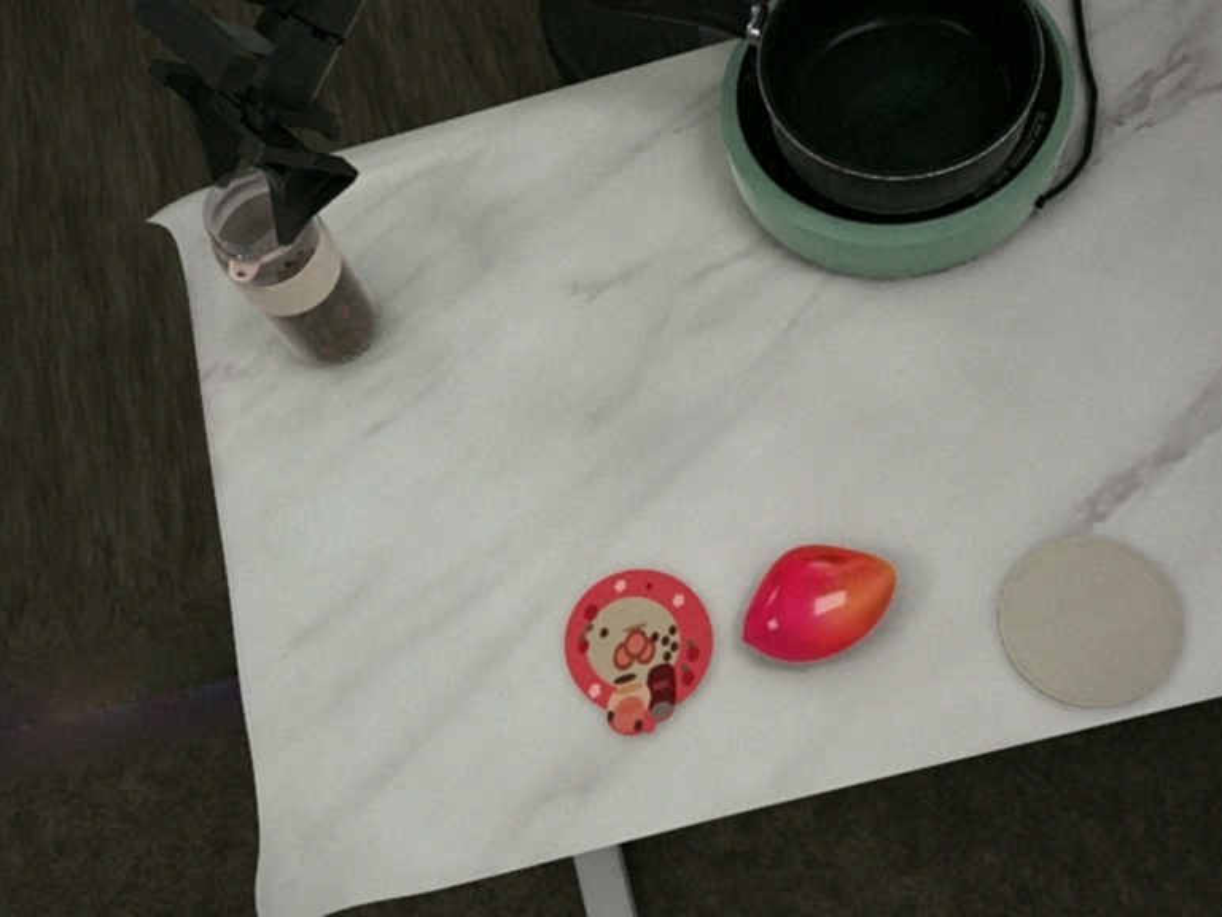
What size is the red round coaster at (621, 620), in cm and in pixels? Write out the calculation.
Physical size: about 11.0 cm
Opposite edges: (582, 692), (697, 597)
Apparent size = sqrt((697 - 582)^2 + (692 - 597)^2) = 149 px
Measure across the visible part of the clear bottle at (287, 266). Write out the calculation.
Physical size: about 8.3 cm
Opposite edges: (248, 301), (330, 230)
Apparent size = sqrt((330 - 248)^2 + (301 - 230)^2) = 108 px
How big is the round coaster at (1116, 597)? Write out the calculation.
Physical size: about 12.4 cm
Opposite edges: (997, 622), (1183, 622)
Apparent size = 1183 - 997 = 186 px
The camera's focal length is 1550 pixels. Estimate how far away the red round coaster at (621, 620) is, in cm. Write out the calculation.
Distance from the camera = focal length * physical size / apparent size = 1550 * 11.0 / 149 = 114.4 cm
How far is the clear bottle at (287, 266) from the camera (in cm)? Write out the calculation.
Distance from the camera = focal length * physical size / apparent size = 1550 * 8.3 / 108 = 119.1 cm
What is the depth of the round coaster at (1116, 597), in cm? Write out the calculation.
Distance from the camera = focal length * physical size / apparent size = 1550 * 12.4 / 186 = 103.3 cm
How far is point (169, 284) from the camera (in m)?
2.232
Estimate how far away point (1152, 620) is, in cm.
107.9
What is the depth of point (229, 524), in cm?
125.6
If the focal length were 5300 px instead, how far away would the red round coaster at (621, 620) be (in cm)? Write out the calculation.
Distance from the camera = focal length * physical size / apparent size = 5300 * 11.0 / 149 = 391.3 cm
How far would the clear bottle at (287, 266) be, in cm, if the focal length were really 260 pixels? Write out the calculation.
Distance from the camera = focal length * physical size / apparent size = 260 * 8.3 / 108 = 20.0 cm
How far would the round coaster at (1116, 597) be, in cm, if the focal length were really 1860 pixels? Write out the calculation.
Distance from the camera = focal length * physical size / apparent size = 1860 * 12.4 / 186 = 124.0 cm
